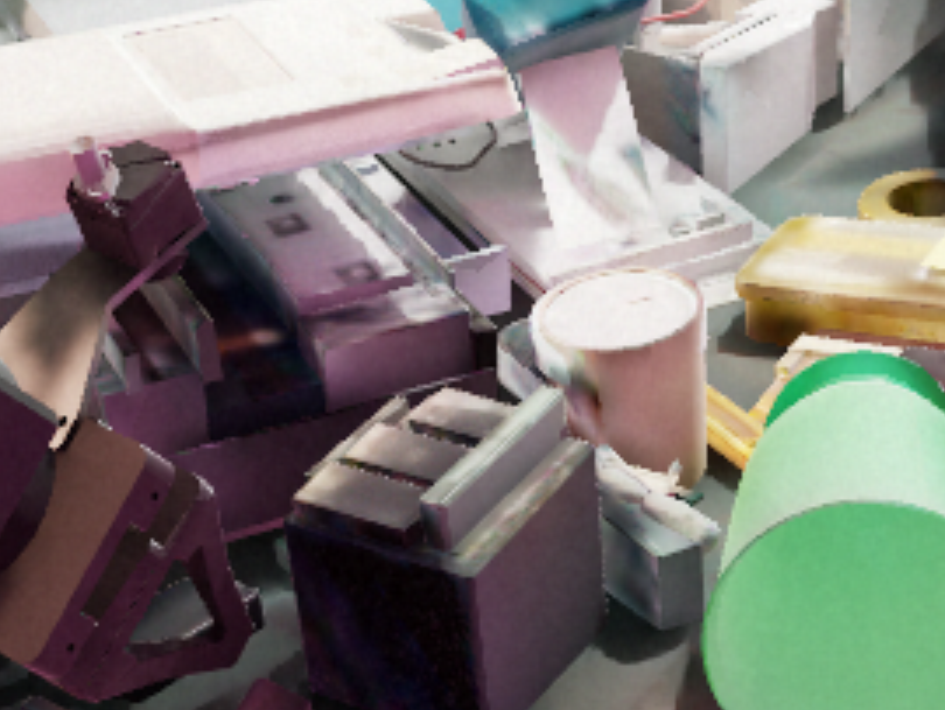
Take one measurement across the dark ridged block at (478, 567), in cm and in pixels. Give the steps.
Real size ≈ 9.4 cm
Endpoints: (290, 580), (601, 559)
Size in the image = √((601 − 290)² + (580 − 559)²) = 312 px
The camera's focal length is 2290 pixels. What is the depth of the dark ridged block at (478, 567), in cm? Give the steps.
Distance = focal length × real size / size in the image = 2290 × 9.4 / 312 = 69.0 cm
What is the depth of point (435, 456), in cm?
65.3
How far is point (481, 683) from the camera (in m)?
0.633
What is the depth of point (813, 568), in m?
0.693
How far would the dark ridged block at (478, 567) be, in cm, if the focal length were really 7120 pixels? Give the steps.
Distance = focal length × real size / size in the image = 7120 × 9.4 / 312 = 214.5 cm
